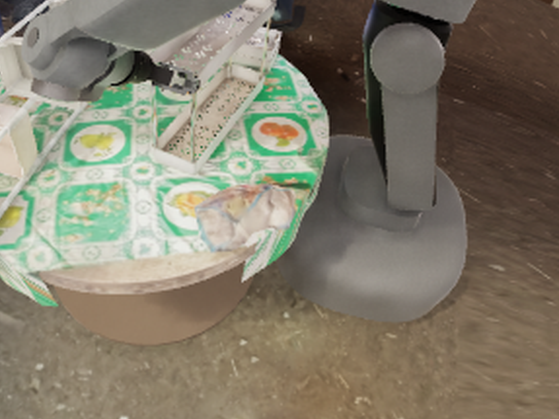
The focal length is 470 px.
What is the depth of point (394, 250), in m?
1.18
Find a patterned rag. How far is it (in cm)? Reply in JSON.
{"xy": [230, 225], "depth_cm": 81.8}
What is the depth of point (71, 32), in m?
0.39
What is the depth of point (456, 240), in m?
1.24
